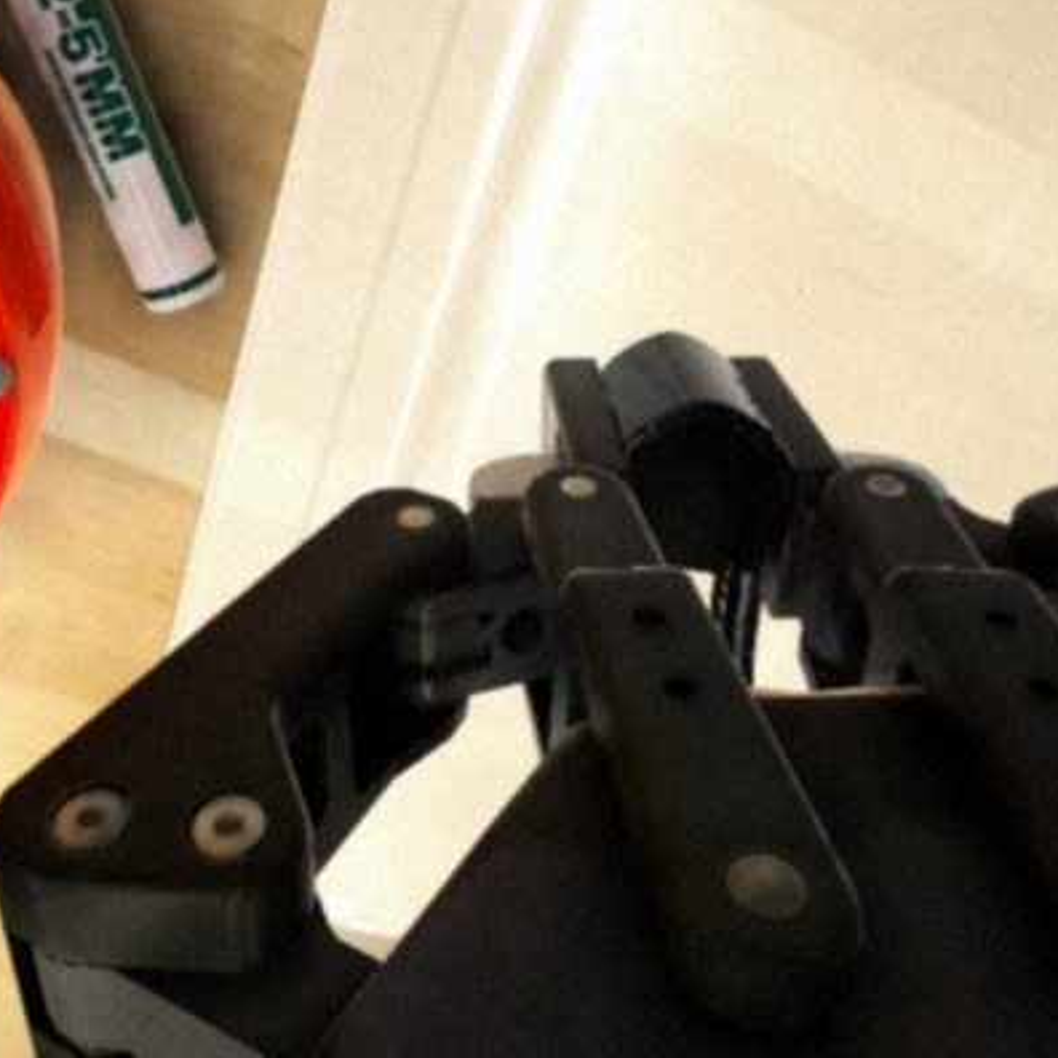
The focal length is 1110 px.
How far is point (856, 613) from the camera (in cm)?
12.5
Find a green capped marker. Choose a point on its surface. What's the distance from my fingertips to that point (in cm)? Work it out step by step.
Where the fingertips would meet: at (650, 414), depth ≈ 16.8 cm
Green capped marker: at (105, 142), depth ≈ 22.0 cm
Ahead = object depth - fingertip depth = 22.0 - 16.8 = 5.2 cm
Right of the fingertips ≈ -9.8 cm
Down from the fingertips ≈ -5.4 cm
Distance = √(ahead² + right² + down²) = √(5.2² + (-9.8)² + (-5.4)²) = 12.3 cm
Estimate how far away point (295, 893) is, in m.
0.08
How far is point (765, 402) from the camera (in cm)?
14.7
